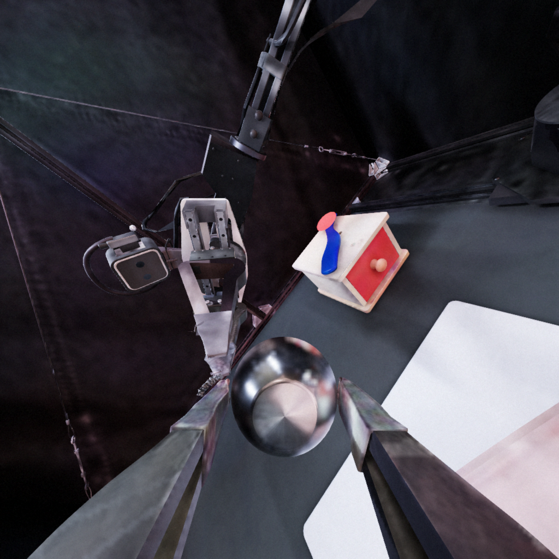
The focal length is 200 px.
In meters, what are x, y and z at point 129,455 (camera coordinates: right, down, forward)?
(-0.369, 0.433, 0.500)

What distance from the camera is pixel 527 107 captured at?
16.09 inches

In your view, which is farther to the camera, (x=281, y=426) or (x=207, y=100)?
(x=207, y=100)

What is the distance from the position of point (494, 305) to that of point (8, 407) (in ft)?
2.695

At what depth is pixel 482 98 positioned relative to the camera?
0.425 meters

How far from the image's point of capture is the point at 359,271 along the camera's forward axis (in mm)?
353

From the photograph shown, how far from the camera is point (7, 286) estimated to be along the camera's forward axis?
1.151ft

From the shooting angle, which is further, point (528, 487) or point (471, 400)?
point (471, 400)

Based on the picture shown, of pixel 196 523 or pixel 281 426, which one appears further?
pixel 196 523

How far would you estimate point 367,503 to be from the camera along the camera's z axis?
0.738ft

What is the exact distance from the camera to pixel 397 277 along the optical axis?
383 millimetres

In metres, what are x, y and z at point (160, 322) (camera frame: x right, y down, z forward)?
(-0.277, 0.101, 0.471)

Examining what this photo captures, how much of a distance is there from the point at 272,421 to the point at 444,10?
652 mm

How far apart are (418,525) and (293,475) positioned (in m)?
0.338

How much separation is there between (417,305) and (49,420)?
2.422 feet

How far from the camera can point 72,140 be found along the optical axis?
351mm

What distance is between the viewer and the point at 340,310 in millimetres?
425

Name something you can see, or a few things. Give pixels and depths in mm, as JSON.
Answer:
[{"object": "small shiny round container", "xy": [292, 405], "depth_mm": 78}, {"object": "blue utensil", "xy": [330, 256], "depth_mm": 350}]
